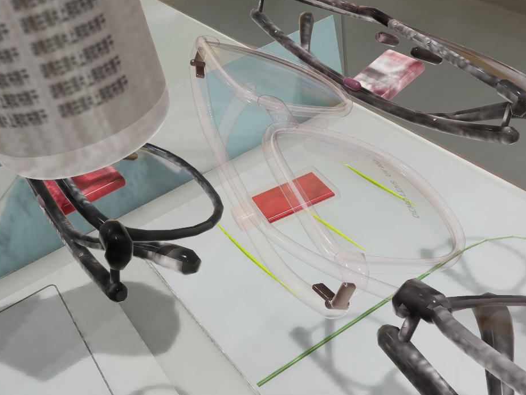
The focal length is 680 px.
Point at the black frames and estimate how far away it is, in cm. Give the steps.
Location: (138, 200)
Edge pixels: (63, 243), (211, 185)
Size in pixels = √((211 − 63)² + (243 − 185)²) = 159 px
Physical size ≈ 4.9 cm
Depth = focal length × physical size / size in pixels = 680 × 4.9 / 159 = 21.0 cm
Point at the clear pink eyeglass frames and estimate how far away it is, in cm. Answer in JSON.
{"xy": [380, 206], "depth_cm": 17.3}
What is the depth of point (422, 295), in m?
0.132
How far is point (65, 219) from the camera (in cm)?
21.7
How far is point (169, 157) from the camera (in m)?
0.229
